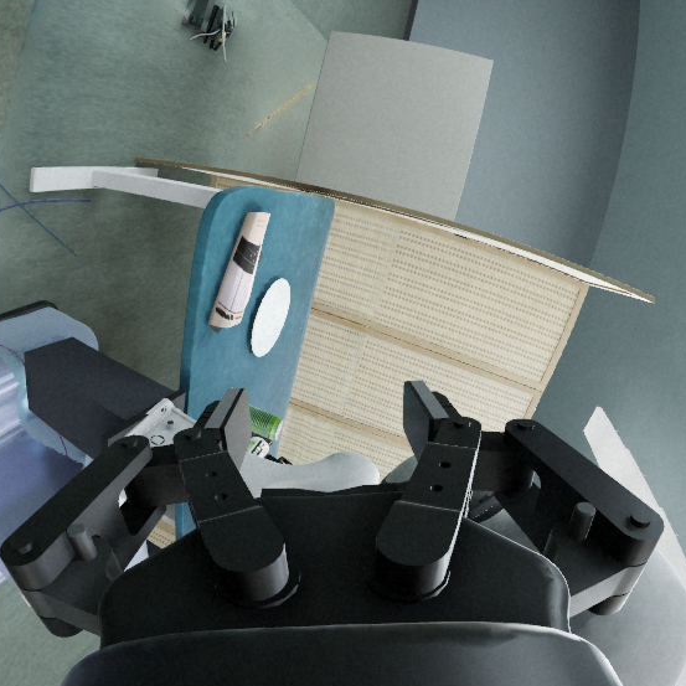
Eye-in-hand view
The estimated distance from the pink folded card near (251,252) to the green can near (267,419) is 385 mm.
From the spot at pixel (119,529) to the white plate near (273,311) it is 944 mm.
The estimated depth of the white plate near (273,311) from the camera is 1006 mm.
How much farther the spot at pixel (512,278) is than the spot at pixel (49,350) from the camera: 779 mm.
